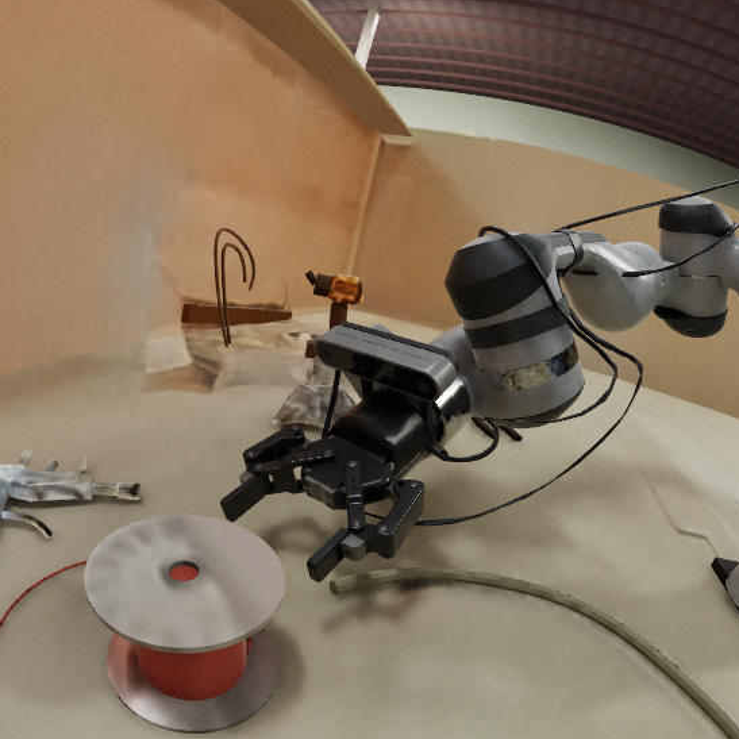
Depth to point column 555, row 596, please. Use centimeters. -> 36.0
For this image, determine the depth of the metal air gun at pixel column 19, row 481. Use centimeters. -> 35.0
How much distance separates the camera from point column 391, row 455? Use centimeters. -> 37.1
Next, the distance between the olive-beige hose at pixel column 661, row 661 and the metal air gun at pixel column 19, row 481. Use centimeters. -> 58.8
